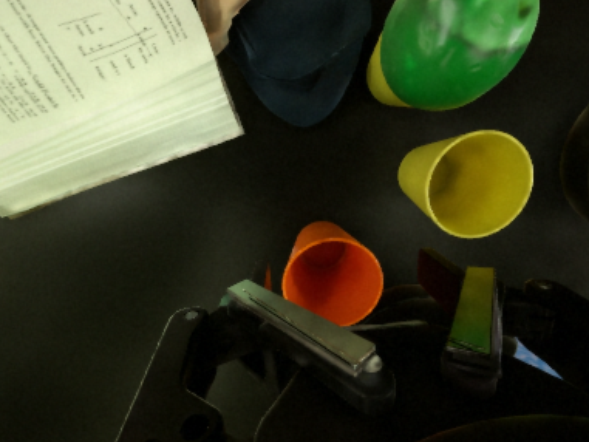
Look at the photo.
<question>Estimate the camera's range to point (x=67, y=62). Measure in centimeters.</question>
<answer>19.8 cm</answer>
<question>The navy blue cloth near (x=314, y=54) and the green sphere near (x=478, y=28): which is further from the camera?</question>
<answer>The navy blue cloth</answer>
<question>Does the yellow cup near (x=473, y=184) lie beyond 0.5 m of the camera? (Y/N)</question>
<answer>N</answer>
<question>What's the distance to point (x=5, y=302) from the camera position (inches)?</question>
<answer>12.1 in</answer>
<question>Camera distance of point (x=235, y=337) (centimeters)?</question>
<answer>10.6 cm</answer>
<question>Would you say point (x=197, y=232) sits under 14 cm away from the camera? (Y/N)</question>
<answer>N</answer>
